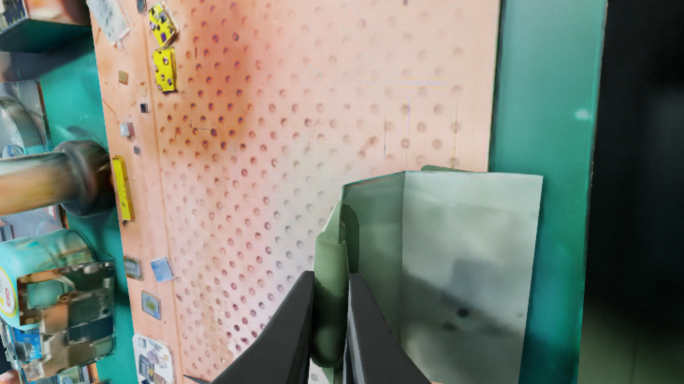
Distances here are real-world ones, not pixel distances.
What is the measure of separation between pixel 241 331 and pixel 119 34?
139mm

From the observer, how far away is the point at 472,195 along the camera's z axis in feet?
0.39

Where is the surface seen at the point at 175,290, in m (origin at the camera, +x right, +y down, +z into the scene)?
(-0.080, 0.047, 0.205)

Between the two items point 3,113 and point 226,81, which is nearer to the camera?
point 226,81

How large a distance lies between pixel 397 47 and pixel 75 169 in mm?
166

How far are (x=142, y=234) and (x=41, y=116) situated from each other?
0.10 metres

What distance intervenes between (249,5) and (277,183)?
64 millimetres

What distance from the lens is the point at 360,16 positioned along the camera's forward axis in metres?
0.13

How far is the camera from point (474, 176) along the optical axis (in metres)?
0.12

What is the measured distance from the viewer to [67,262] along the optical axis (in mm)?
226

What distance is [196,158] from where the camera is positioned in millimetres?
178

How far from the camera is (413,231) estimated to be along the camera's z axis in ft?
0.41

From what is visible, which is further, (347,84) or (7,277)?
(7,277)

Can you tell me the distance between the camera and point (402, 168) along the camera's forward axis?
0.442 ft

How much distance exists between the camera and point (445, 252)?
4.95 inches

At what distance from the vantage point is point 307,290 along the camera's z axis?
3.64 inches

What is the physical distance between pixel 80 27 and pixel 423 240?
0.596ft

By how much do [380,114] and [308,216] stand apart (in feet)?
0.15

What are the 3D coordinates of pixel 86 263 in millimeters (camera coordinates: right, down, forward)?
(-132, 37, 219)

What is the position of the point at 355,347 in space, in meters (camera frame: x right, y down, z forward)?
(0.002, 0.028, 0.078)

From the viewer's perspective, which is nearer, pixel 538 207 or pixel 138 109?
pixel 538 207

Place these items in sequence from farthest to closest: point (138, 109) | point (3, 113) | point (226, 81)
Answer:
point (3, 113) > point (138, 109) > point (226, 81)

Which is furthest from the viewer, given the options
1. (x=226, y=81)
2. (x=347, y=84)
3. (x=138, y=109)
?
(x=138, y=109)
